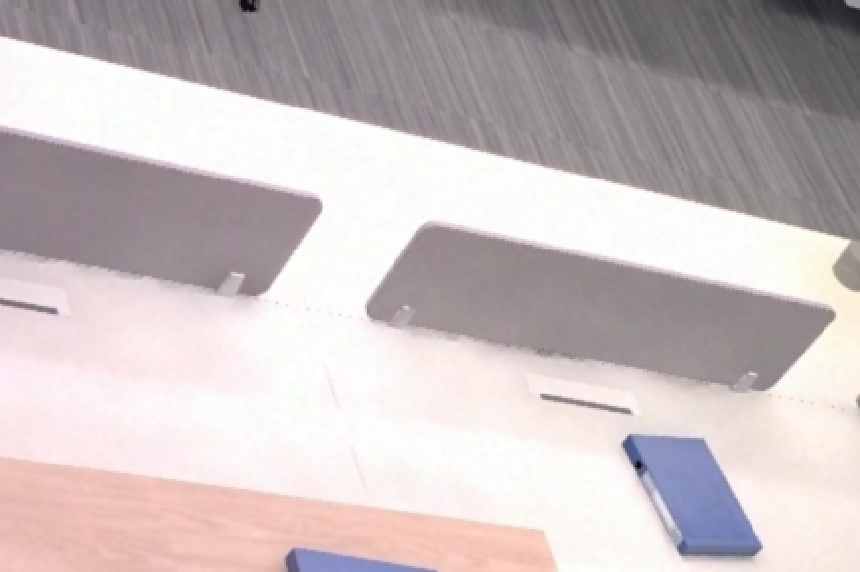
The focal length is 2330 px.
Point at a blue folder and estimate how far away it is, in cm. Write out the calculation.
Position in the image: (683, 484)
Edge pixels: (660, 436), (723, 556)
Span in pixels = sqrt((723 - 660)^2 + (556 - 436)^2) = 136 px
True span: about 32.2 cm
Depth = focal length * true span / span in pixels = 2330 * 32.2 / 136 = 551.7 cm
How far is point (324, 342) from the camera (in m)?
4.983
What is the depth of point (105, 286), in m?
4.750
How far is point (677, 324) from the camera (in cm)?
538.1
